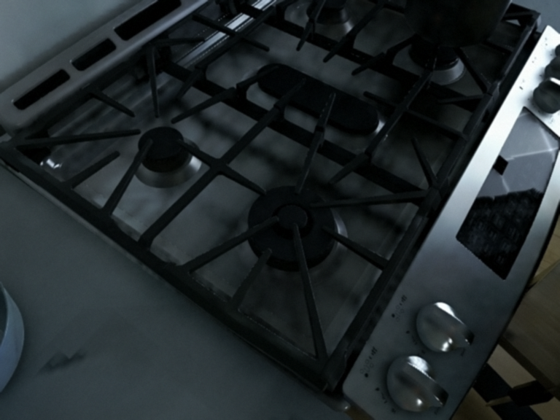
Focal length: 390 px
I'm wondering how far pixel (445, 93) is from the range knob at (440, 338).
Approx. 0.409 m
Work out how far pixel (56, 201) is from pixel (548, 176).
Approx. 0.699 m
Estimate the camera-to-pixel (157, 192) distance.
Approx. 0.575 m
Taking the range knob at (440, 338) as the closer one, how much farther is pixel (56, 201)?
Approx. 0.108 m
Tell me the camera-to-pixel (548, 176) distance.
Approx. 0.584 m
